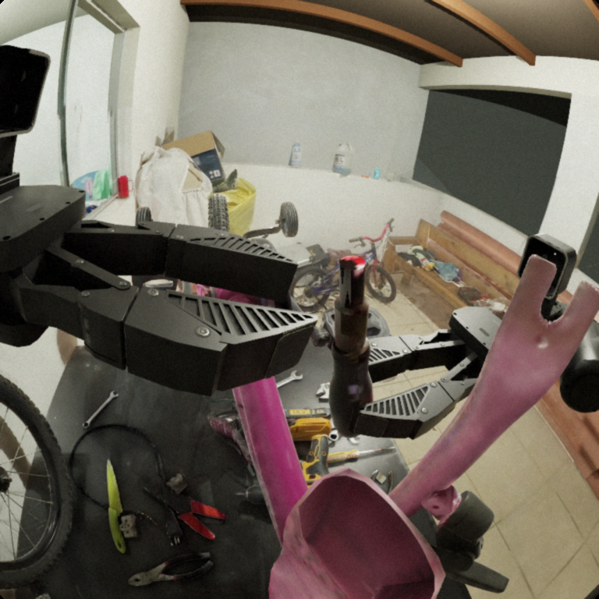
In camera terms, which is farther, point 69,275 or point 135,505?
point 135,505

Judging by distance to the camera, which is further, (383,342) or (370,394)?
(383,342)

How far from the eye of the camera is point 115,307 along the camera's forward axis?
0.285 feet

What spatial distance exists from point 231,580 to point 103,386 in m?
0.582

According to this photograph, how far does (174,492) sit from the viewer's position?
45.1 centimetres

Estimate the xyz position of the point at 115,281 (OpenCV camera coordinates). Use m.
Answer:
(-0.071, -0.007, 0.097)

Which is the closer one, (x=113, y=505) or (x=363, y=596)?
(x=363, y=596)

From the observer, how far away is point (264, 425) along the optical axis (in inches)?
11.48

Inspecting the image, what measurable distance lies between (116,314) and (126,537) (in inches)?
22.73

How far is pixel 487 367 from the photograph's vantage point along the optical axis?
97 millimetres

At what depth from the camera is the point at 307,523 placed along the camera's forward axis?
0.024 metres

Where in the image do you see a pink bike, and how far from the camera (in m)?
(391,558), 0.015 m

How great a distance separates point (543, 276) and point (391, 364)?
0.168m

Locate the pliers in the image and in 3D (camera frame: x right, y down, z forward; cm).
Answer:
(157, 571), at (-25.3, 48.2, 30.7)

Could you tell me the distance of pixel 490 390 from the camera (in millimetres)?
94

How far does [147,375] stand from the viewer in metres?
0.094

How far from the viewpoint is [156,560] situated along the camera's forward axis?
1.084 ft

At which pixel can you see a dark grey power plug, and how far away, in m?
[172, 523], 0.391 m

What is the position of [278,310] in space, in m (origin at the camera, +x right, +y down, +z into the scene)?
(-0.009, 0.005, 0.119)

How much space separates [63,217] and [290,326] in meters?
0.122
